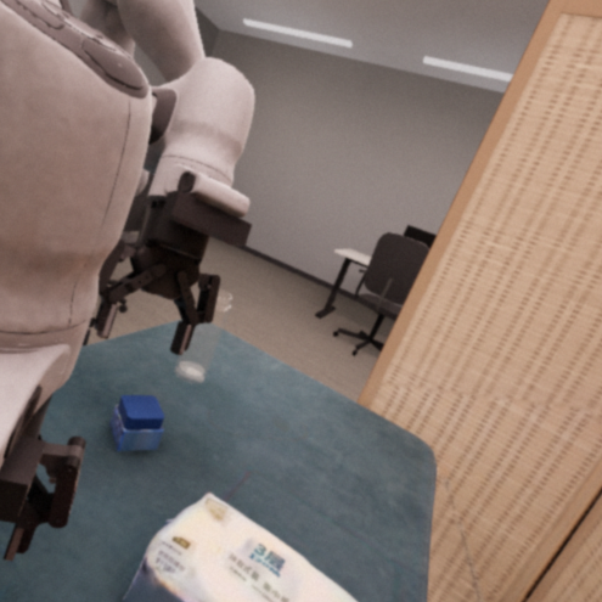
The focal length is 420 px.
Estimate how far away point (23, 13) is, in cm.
15.1
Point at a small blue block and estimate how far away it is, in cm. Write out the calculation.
Position in the image: (142, 414)
Endpoints: (136, 395), (136, 449)
Apparent size = 449 - 395 = 54 px
True size ≈ 7.9 cm
Distance from the camera = focal length × true size / apparent size = 420 × 7.9 / 54 = 61.4 cm
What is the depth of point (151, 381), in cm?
81.1
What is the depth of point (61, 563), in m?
0.432
